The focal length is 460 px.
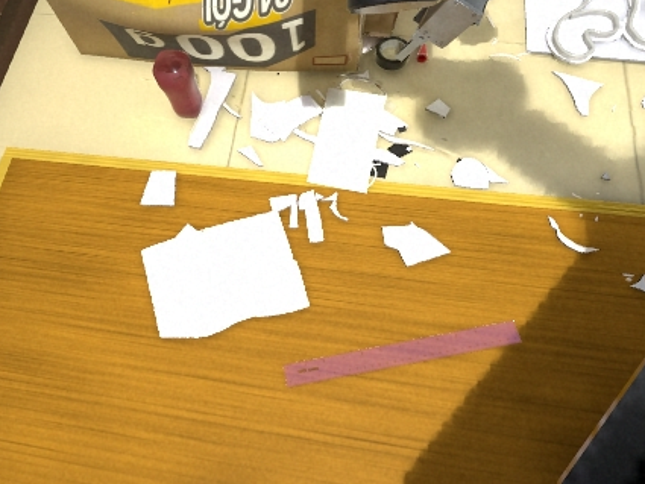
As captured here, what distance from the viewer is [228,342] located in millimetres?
639

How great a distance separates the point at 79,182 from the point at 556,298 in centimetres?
72.1

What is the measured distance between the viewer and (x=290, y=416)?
61.6cm

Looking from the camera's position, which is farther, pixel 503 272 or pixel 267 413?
pixel 503 272

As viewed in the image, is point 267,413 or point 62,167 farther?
point 62,167

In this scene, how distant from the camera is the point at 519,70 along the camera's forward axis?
30.52 inches

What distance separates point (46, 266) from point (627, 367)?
805mm

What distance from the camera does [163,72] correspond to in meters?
0.62

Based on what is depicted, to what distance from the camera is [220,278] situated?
65.1cm

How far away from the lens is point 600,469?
48.3 centimetres

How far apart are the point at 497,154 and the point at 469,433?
395mm

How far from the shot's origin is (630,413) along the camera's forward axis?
0.50 m

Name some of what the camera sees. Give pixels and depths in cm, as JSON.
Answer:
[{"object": "pink plastic ruler", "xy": [454, 345], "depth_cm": 64.5}, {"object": "white wavy strip", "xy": [563, 35], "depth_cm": 78.2}]

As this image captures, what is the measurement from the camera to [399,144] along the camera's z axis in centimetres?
73.2

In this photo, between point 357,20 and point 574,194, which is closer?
point 357,20

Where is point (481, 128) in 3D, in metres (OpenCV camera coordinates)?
(0.244, -0.181, 0.744)

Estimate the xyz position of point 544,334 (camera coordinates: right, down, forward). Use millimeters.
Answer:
(283, 116, 656)

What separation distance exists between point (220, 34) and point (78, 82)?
1.039 ft
